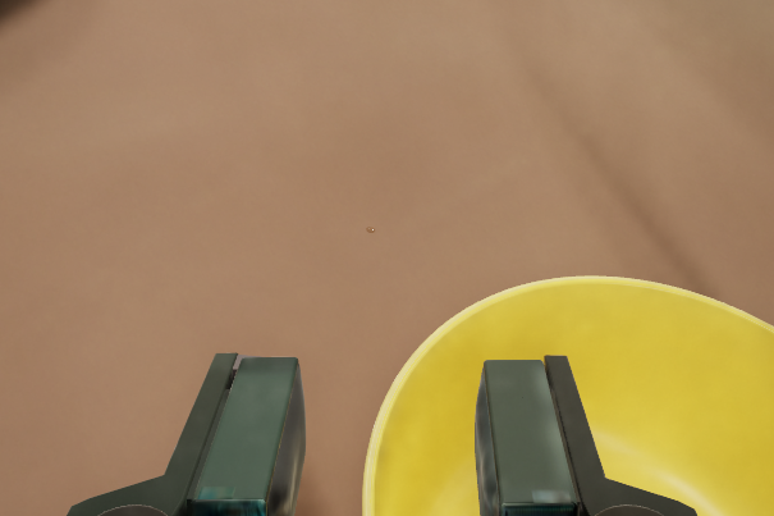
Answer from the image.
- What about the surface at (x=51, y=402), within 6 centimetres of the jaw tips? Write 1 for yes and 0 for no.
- 0
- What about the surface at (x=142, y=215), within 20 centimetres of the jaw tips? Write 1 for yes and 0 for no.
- 1
